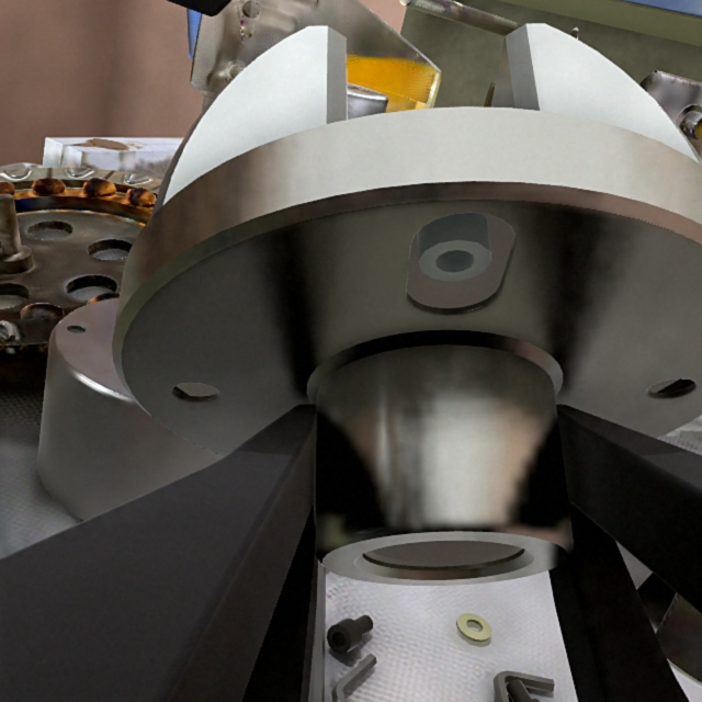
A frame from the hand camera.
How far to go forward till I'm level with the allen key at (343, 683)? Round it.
4cm
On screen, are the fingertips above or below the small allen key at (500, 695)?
above
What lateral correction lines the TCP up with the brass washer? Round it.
right 3cm
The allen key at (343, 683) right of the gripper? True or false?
false
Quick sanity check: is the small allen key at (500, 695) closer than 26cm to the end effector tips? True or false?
true
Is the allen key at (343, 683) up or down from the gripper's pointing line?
down
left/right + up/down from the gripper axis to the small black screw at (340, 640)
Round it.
left 1cm, down 10cm
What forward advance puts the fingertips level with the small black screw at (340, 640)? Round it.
6cm
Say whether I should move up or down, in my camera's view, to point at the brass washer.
down
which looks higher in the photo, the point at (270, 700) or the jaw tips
the jaw tips
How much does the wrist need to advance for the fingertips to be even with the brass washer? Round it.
8cm
